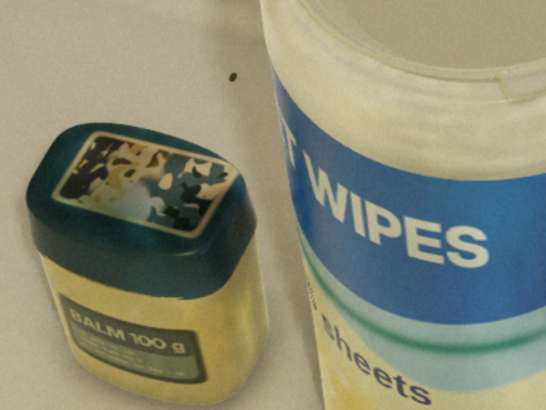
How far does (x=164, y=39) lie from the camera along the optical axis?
0.970 metres

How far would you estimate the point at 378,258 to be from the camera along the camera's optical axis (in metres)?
0.737

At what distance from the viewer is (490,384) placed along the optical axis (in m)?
0.768

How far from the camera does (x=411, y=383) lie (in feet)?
2.557

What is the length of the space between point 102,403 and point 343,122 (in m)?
0.220

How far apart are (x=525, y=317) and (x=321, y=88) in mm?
90

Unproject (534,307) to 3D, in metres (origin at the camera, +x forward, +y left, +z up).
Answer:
(0.740, -0.064, -0.025)

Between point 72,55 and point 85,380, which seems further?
point 72,55

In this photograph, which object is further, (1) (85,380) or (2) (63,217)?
(1) (85,380)

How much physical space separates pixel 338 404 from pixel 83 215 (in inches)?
3.48

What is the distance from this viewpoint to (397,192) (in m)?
0.708

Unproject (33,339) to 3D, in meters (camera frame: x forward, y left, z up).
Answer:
(0.907, 0.073, -0.041)

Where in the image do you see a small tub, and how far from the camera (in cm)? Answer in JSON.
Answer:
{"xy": [104, 324], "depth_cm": 85.9}

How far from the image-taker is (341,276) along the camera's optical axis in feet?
2.494

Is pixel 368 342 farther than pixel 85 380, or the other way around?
pixel 85 380

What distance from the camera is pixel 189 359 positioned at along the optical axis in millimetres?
862

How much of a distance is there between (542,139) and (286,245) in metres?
0.242

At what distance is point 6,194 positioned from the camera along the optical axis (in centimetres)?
94.0
